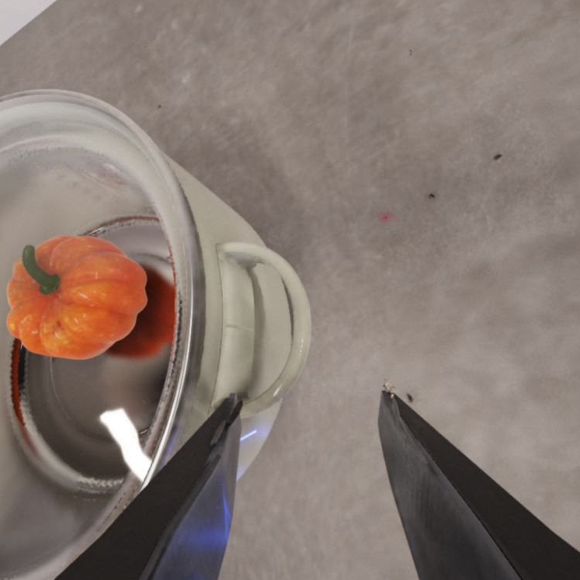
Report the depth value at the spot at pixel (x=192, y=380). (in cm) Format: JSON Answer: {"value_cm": 10.3}
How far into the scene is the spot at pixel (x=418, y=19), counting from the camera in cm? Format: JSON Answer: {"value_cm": 26.0}
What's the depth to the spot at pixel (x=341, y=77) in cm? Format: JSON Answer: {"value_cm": 27.0}
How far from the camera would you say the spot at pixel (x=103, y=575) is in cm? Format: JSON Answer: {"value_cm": 3.5}
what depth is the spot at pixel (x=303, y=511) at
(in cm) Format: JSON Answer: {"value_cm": 20.8}
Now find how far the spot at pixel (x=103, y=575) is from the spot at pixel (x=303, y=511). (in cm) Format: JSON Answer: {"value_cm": 21.1}
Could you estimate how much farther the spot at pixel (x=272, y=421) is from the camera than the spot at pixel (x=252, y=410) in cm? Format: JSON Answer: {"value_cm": 7.5}
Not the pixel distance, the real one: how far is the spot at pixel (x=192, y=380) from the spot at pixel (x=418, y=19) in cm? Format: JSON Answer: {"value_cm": 33.9}
